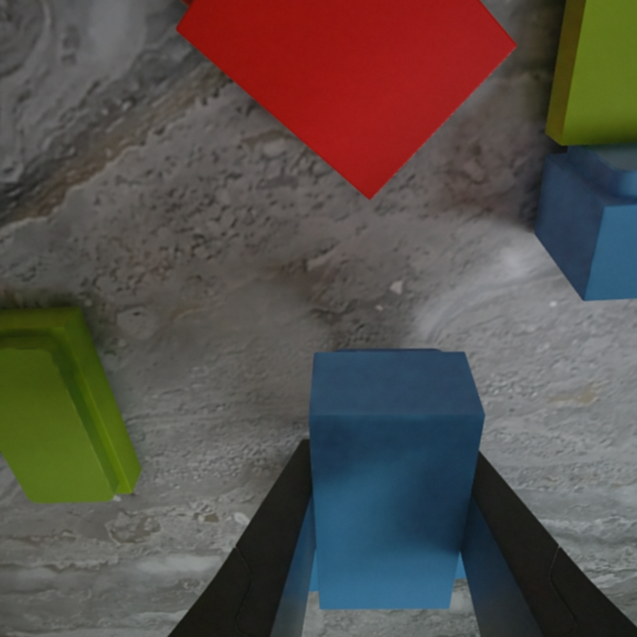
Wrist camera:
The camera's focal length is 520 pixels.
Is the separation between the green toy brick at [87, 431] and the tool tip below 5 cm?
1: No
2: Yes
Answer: 1
